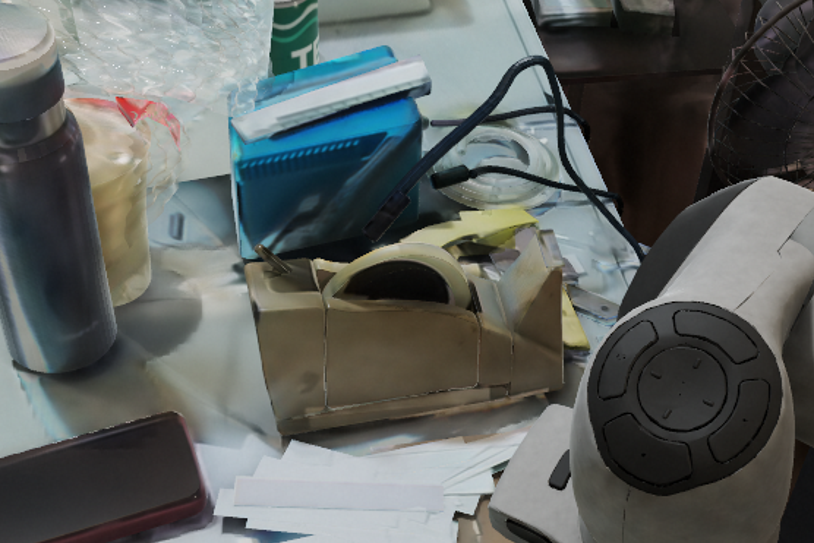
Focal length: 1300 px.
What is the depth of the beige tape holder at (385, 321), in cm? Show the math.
Physical span ≈ 19.5 cm
Opposite edges: (257, 342), (562, 293)
Span in the image = √((562 − 257)² + (342 − 293)²) = 309 px
Depth = focal length × physical span / span in the image = 1300 × 19.5 / 309 = 82.0 cm
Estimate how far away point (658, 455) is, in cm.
45.8
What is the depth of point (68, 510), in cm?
77.4
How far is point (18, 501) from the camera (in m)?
0.776
